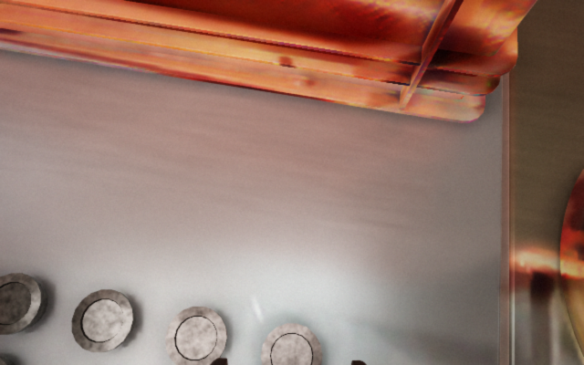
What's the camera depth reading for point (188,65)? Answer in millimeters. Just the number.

211

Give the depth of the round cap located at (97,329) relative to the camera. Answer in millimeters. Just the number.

164

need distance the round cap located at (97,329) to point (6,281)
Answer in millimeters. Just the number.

43

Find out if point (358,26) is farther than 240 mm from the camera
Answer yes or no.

no

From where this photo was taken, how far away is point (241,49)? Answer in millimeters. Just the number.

190

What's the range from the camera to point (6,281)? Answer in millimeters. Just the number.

169

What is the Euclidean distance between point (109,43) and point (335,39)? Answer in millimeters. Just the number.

117

